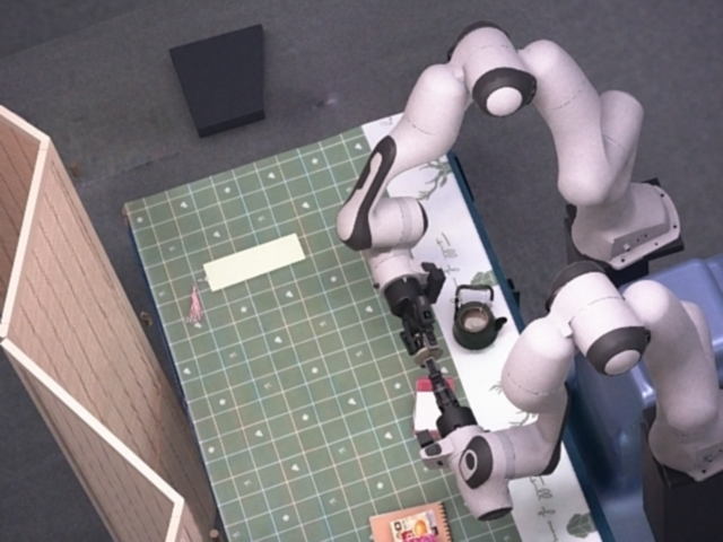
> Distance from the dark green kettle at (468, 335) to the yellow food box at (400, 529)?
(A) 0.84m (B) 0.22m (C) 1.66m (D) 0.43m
D
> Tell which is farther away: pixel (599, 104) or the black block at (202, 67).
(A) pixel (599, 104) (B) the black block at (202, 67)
B
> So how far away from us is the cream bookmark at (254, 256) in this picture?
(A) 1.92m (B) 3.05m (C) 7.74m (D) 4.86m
D
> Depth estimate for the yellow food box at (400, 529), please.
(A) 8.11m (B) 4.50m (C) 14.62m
B
